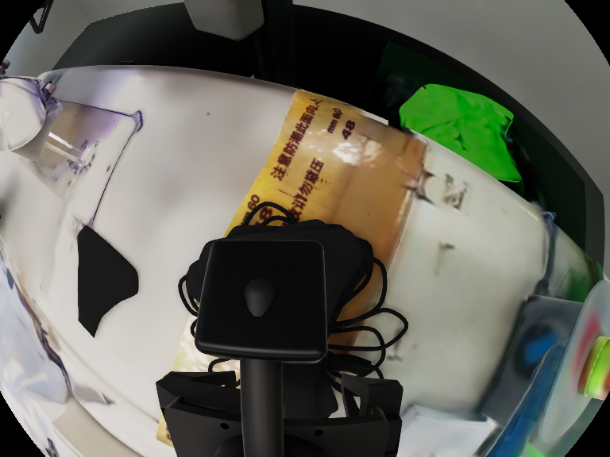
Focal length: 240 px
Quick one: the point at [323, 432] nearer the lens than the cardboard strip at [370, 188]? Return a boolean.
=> true
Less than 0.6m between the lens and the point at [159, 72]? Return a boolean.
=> true
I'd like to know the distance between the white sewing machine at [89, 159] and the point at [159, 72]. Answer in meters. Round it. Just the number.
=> 0.19
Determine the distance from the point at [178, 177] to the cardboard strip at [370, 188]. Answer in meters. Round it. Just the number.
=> 0.24
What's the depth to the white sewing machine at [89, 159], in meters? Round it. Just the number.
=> 0.28
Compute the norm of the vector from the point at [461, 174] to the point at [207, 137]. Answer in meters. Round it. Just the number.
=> 0.35
